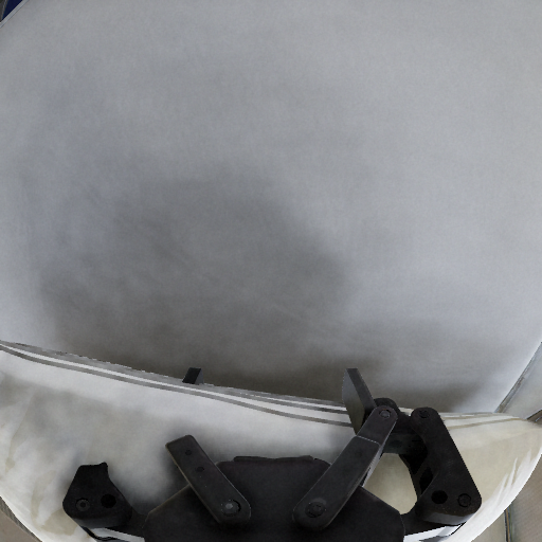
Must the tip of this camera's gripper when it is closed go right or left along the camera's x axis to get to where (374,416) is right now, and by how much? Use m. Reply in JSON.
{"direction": "right", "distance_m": 0.043}

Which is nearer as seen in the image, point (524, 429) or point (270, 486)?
point (270, 486)

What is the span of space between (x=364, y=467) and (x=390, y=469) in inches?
2.02

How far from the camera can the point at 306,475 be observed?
0.246 ft

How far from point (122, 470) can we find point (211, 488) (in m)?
0.036

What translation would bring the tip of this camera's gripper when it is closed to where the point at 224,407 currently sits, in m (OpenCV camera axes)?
(-0.022, -0.001, -0.049)

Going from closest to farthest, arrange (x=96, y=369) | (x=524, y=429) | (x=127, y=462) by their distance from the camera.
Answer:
(x=127, y=462) < (x=96, y=369) < (x=524, y=429)

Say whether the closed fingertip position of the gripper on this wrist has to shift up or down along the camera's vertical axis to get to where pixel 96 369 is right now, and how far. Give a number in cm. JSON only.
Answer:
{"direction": "up", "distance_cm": 1.8}

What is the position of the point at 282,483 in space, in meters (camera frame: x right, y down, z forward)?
(0.004, 0.072, 0.072)

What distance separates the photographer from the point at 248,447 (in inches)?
3.79

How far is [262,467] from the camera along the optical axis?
0.260 feet

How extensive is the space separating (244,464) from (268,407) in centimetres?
4.6

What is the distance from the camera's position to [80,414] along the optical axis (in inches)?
2.93

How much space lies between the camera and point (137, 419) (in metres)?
0.086

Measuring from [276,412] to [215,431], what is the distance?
0.039 meters

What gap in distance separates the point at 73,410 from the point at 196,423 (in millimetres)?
50

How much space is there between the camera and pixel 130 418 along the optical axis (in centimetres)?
8.5

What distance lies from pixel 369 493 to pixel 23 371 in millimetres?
136

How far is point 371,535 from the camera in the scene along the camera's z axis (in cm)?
4.9

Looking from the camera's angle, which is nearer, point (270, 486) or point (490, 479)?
point (270, 486)

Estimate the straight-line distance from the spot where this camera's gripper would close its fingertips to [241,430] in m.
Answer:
0.060

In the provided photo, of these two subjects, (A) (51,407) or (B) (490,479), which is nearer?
(A) (51,407)

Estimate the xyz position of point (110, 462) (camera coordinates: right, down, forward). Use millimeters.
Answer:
(-59, 70, 70)

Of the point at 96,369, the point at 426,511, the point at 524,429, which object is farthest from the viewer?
the point at 524,429

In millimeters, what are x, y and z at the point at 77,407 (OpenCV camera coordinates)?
(-73, 52, 75)

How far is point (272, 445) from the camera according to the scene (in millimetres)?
101

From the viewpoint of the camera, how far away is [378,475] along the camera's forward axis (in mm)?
97
